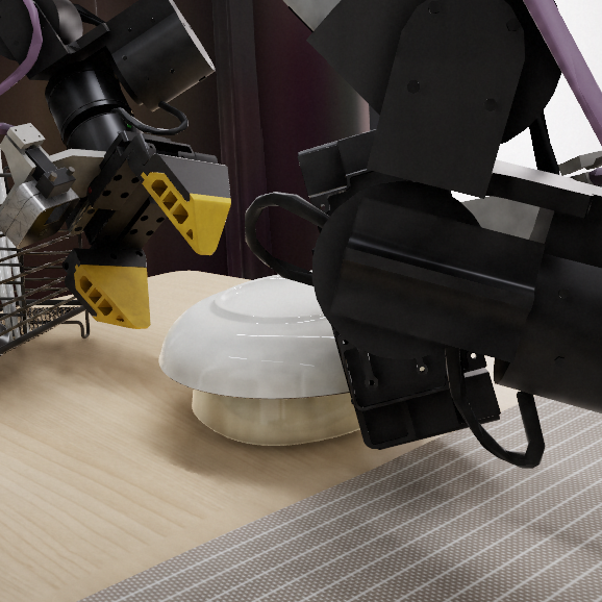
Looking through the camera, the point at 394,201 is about 27 cm away.
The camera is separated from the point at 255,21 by 183 cm.
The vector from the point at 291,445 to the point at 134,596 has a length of 16 cm.
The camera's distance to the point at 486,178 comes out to 24 cm.
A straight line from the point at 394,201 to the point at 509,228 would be 11 cm long.
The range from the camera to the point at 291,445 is 48 cm.
